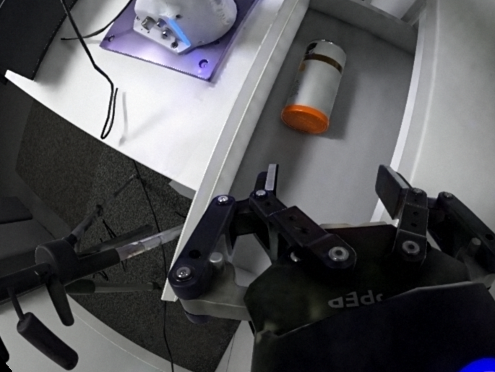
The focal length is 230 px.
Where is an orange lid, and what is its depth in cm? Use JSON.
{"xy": [295, 120], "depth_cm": 36.5}
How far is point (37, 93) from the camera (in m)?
0.389
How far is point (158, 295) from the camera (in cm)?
103.3
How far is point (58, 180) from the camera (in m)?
1.078
